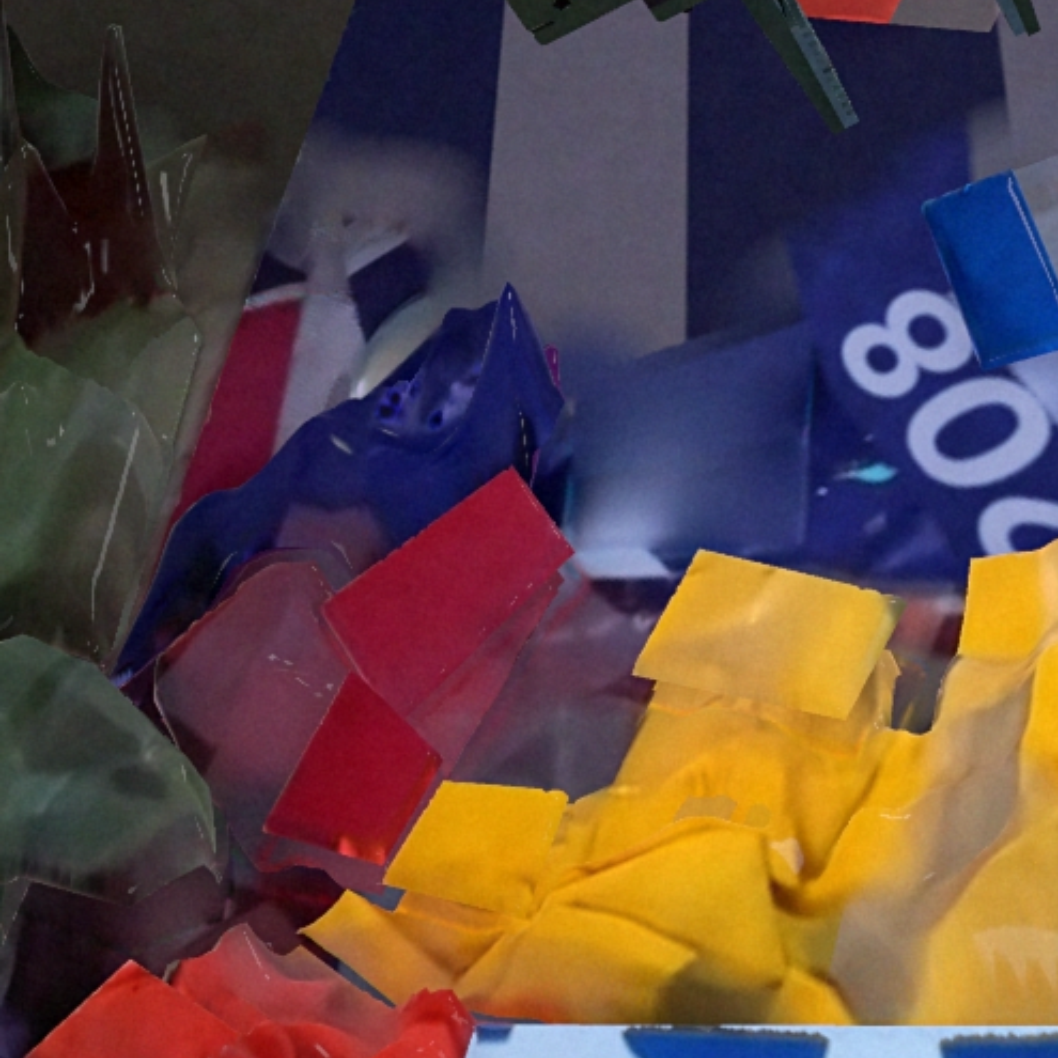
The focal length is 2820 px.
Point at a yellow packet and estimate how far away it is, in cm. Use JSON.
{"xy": [492, 858], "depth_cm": 65.4}
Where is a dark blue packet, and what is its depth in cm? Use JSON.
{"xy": [345, 467], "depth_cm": 73.4}
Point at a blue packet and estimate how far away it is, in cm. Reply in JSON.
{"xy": [1012, 261], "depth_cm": 71.5}
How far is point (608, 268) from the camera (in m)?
0.774
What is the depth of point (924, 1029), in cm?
58.5
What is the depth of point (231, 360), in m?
0.806
